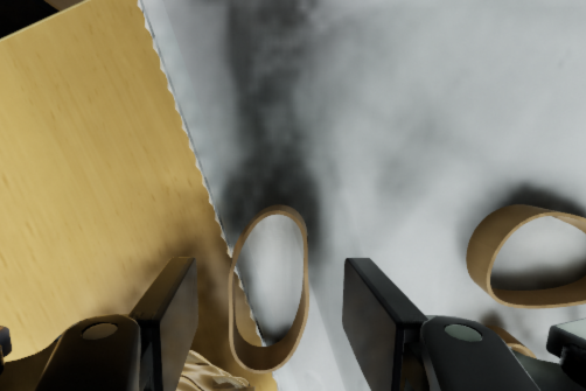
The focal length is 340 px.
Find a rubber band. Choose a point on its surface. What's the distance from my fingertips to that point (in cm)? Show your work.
Where the fingertips would meet: at (270, 289), depth ~ 10.2 cm
Rubber band: at (481, 253), depth ~ 11.4 cm
Ahead = object depth - fingertip depth = 11.4 - 10.2 = 1.2 cm
Right of the fingertips ~ 7.0 cm
Down from the fingertips ~ -0.9 cm
Total distance = sqrt(ahead**2 + right**2 + down**2) = sqrt(1.2**2 + 7.0**2 + (-0.9)**2) = 7.2 cm
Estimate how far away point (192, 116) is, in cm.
10.6
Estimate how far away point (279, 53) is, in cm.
10.4
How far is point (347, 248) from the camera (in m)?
0.119
